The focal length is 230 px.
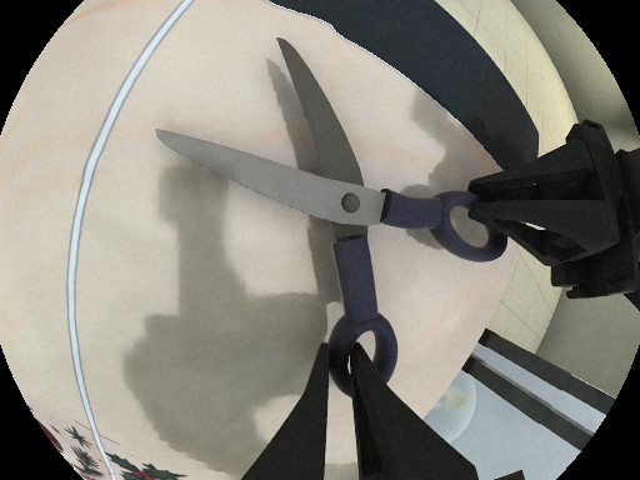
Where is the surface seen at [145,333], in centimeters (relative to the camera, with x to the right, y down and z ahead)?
(-10.0, 5.3, 9.9)

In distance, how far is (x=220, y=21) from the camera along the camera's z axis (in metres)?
0.084

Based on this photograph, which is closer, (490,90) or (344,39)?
(344,39)

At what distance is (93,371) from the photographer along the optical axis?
8.7 cm

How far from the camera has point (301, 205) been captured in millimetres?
86

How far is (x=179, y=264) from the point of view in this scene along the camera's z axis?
0.331 feet

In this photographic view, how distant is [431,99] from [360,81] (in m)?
0.056

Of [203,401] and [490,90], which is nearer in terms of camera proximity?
[203,401]

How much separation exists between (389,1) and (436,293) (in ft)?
0.766

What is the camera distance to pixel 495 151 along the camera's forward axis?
15.4 cm

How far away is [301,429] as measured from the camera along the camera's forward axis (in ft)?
0.156

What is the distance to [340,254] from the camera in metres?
0.091

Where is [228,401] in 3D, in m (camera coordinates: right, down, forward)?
(-0.060, 0.106, 0.118)

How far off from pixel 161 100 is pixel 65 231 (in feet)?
0.312

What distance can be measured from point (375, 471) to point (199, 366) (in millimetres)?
109

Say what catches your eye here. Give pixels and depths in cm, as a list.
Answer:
- purple handled scissors (404,211): 9.3 cm

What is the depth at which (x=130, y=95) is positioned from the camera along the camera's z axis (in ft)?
0.256

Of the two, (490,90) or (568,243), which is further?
(490,90)
